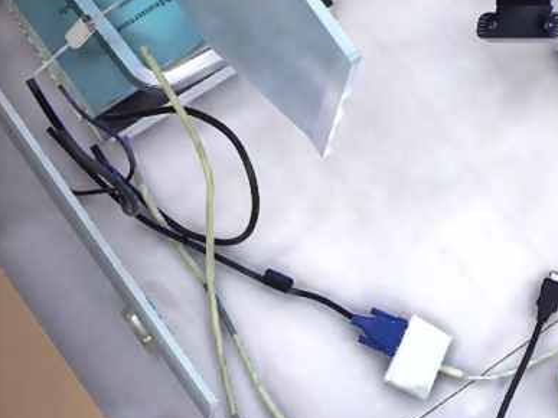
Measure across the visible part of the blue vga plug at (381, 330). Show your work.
Real span ≈ 4.3 cm
Edges: (353, 317), (400, 340)
Apparent span = √((400 - 353)² + (340 - 317)²) = 52 px
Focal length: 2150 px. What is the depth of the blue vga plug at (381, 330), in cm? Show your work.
Depth = focal length · real span / apparent span = 2150 · 4.3 / 52 = 177.8 cm
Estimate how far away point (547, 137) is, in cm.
182.5
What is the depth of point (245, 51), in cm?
149.6
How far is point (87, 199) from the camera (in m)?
1.749
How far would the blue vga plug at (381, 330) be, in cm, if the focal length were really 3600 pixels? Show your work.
Depth = focal length · real span / apparent span = 3600 · 4.3 / 52 = 297.7 cm
